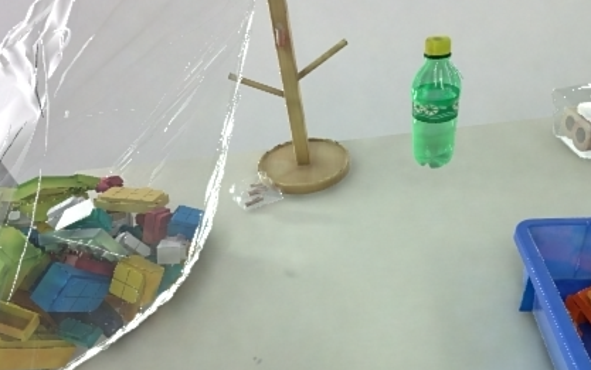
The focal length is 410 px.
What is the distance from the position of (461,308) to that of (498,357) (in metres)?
0.053

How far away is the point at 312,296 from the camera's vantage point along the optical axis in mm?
395

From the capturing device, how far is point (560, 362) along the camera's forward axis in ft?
0.912

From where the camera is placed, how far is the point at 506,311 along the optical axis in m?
0.342

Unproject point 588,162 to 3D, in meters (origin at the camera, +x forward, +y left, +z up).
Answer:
(0.501, -0.384, 0.029)

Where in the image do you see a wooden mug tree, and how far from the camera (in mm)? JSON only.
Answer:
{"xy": [294, 160], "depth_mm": 593}

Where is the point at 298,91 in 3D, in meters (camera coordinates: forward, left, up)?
(0.522, -0.009, 0.115)

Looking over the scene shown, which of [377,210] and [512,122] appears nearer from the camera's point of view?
[377,210]

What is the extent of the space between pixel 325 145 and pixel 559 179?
31.6 centimetres

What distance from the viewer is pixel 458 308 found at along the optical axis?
1.160ft

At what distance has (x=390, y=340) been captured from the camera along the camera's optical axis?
0.339m

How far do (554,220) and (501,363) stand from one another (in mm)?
129

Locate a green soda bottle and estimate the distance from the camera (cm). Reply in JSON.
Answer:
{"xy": [427, 116], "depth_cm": 49.8}

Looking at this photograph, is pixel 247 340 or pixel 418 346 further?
pixel 247 340

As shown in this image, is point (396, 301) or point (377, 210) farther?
point (377, 210)

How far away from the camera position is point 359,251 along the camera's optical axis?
1.429 ft

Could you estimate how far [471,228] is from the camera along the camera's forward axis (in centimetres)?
43.5

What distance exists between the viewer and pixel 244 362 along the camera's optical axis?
1.143 feet

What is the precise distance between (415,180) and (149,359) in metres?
0.362
